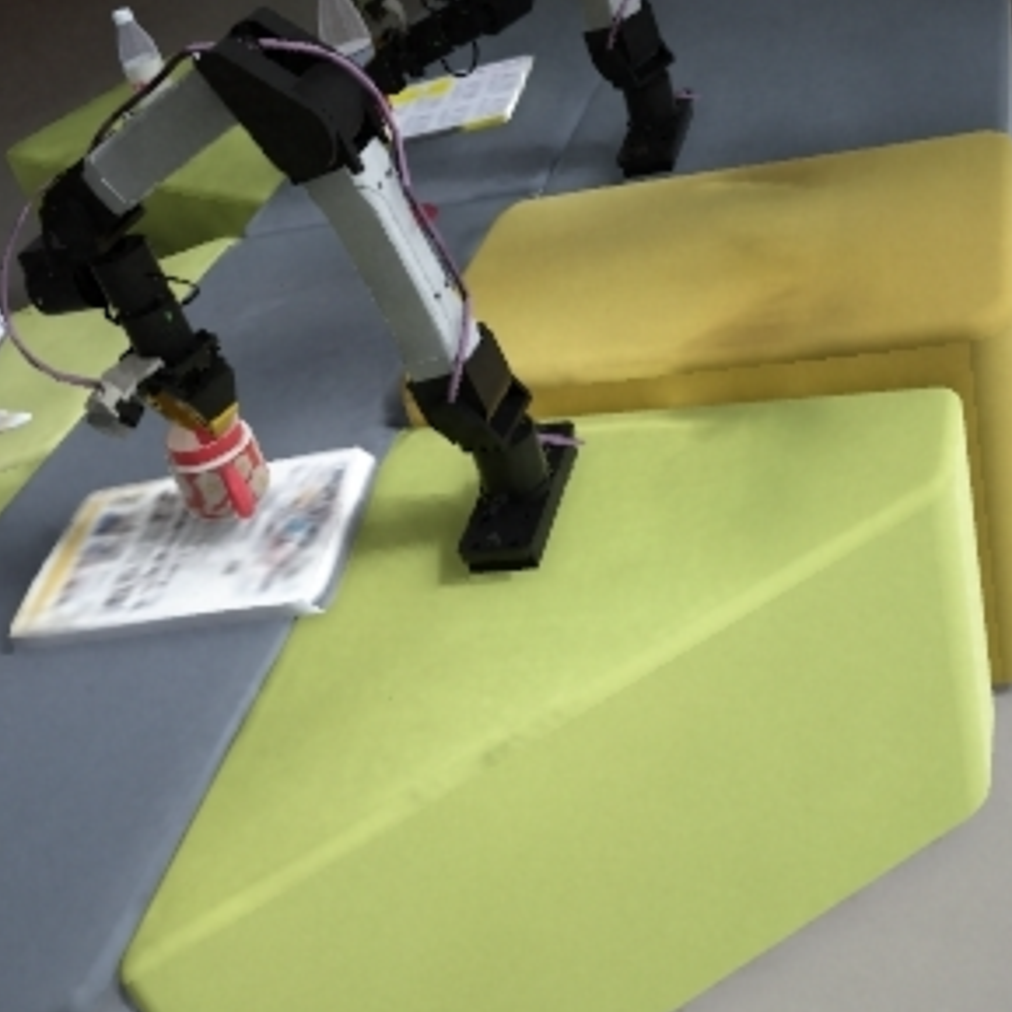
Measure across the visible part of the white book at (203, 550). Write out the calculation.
Physical size ≈ 34.4 cm
Edges: (35, 579), (360, 525)
Apparent size = sqrt((360 - 35)^2 + (579 - 525)^2) = 329 px
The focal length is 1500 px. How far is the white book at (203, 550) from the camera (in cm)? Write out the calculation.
Distance from the camera = focal length * physical size / apparent size = 1500 * 34.4 / 329 = 156.8 cm
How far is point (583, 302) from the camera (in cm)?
158.2
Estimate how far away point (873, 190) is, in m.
1.584
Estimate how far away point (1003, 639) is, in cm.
155.7
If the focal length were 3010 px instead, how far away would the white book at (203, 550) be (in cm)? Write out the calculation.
Distance from the camera = focal length * physical size / apparent size = 3010 * 34.4 / 329 = 314.7 cm
